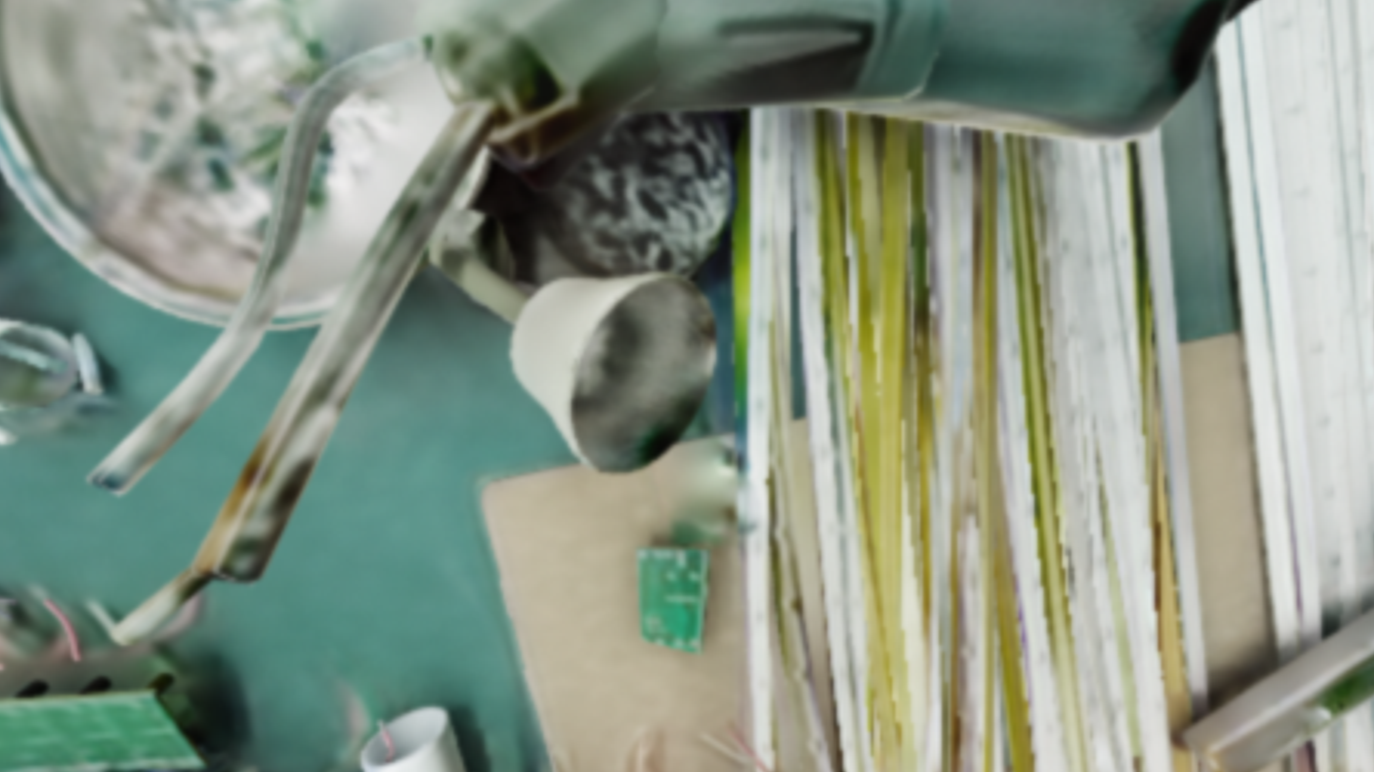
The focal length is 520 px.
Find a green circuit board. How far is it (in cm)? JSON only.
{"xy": [687, 612], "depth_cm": 17.2}
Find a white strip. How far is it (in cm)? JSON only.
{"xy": [1239, 134], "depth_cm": 16.1}
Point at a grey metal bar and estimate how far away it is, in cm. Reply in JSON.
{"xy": [1329, 696], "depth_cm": 16.9}
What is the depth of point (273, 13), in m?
0.155
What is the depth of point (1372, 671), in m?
0.168
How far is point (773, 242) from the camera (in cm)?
16.4
